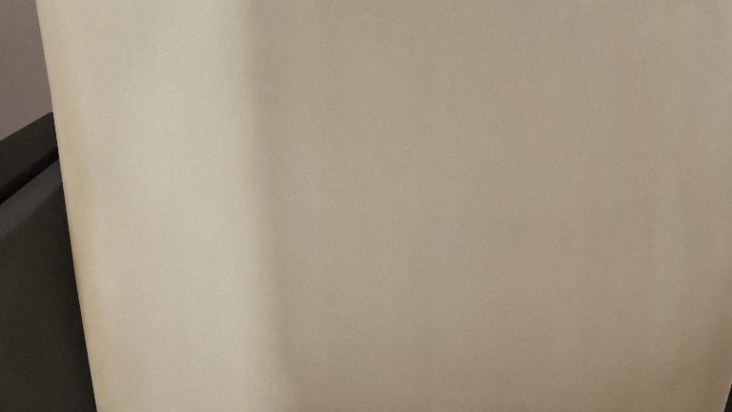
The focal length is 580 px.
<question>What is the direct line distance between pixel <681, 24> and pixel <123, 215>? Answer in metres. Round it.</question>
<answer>approx. 0.03 metres</answer>
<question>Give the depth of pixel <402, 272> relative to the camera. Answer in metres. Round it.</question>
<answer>approx. 0.03 metres</answer>
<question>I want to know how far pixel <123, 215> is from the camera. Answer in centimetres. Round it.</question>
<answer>approx. 3 centimetres</answer>
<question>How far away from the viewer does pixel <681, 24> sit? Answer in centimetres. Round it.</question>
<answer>approx. 3 centimetres</answer>
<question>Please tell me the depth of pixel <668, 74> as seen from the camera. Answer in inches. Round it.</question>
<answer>approx. 1 inch</answer>
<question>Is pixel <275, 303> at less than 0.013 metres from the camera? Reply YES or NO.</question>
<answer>NO</answer>
